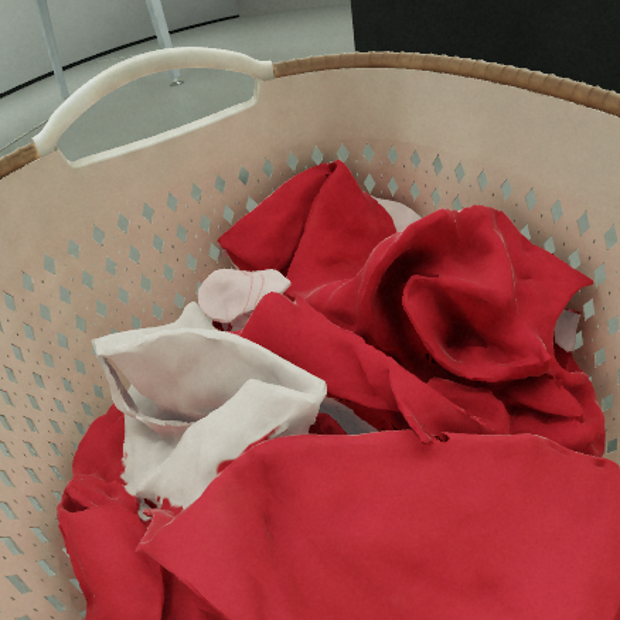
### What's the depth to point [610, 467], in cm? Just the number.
11.9

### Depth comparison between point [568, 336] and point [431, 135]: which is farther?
point [431, 135]

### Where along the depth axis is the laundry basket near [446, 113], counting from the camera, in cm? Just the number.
18.5

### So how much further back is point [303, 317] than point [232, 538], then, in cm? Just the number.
6.6

